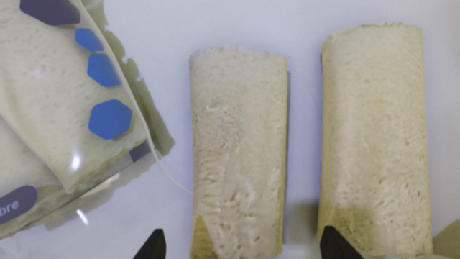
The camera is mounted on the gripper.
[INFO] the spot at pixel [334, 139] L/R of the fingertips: Right
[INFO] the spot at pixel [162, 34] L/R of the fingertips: Left
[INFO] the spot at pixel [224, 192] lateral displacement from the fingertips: 0.3 inches to the left
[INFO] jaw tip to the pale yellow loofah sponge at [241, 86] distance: 3.3 inches
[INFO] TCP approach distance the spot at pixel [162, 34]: 5.5 inches
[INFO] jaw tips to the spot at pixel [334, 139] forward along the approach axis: 2.5 inches
